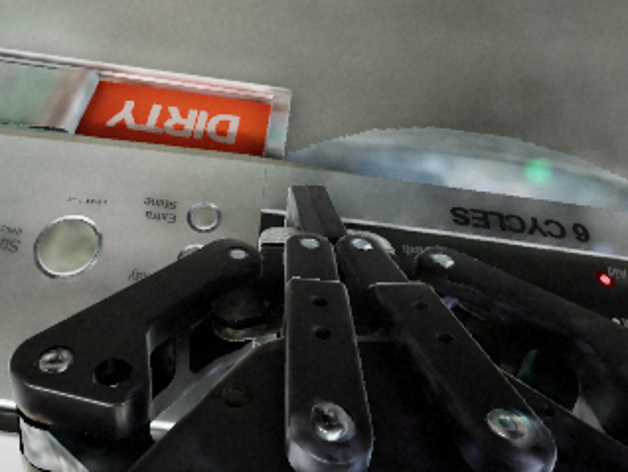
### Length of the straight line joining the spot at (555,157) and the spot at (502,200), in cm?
My estimate is 5.9 centimeters.

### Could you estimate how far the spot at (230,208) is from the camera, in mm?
172 millimeters.

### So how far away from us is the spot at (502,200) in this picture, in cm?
Roughly 19.4 centimeters.

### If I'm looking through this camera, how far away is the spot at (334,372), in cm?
The camera is 8.1 centimeters from the spot at (334,372).

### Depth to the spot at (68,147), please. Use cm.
Around 17.4 centimeters.

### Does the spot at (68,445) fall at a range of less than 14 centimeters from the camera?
Yes

